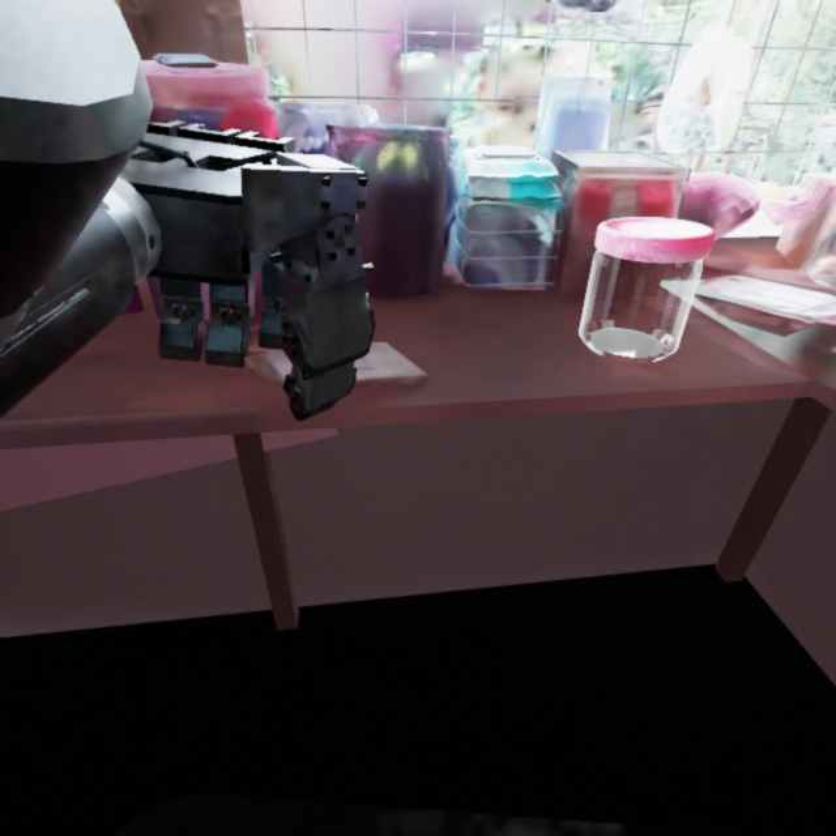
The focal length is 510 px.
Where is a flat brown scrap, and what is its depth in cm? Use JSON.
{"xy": [749, 315], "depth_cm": 48.2}
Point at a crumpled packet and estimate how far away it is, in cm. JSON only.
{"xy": [751, 288], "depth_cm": 53.2}
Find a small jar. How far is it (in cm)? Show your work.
Pixel: (618, 293)
Edge pixels: (628, 361), (647, 262)
Size in pixels = √((647 − 628)² + (361 − 262)²) = 101 px
True size ≈ 7.7 cm
Depth = focal length × true size ÷ size in pixels = 510 × 7.7 ÷ 101 = 38.9 cm
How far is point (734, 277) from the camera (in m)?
0.562
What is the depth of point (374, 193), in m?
0.474
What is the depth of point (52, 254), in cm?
3.6
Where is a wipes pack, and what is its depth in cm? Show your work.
Pixel: (525, 246)
Edge pixels: (456, 232), (559, 248)
Size in pixels = √((559 − 456)² + (248 − 232)²) = 104 px
True size ≈ 11.9 cm
Depth = focal length × true size ÷ size in pixels = 510 × 11.9 ÷ 104 = 58.4 cm
